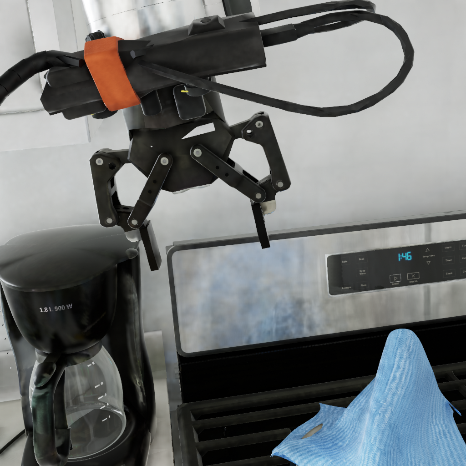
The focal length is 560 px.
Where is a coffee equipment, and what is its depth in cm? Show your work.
Position in the image: (87, 392)
Endpoints: (70, 353), (82, 457)
Span in the image = √((82 - 70)² + (457 - 353)²) = 105 px
Actual span ≈ 14.7 cm
Distance from the camera = focal length × actual span / span in the image = 560 × 14.7 / 105 = 78.4 cm
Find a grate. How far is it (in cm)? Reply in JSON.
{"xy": [189, 454], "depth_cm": 76.3}
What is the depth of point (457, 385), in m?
0.887
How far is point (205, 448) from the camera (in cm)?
78.3
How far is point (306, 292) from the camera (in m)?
0.882
